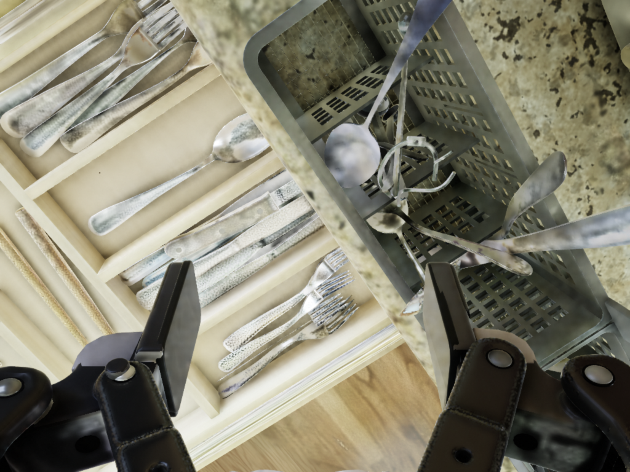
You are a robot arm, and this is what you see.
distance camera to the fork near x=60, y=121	48.7 cm.
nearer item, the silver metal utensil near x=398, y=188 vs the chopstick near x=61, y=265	The silver metal utensil.
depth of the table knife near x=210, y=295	56.2 cm.
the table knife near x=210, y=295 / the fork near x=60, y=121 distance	20.8 cm.
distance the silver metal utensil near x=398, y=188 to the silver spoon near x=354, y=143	6.2 cm.
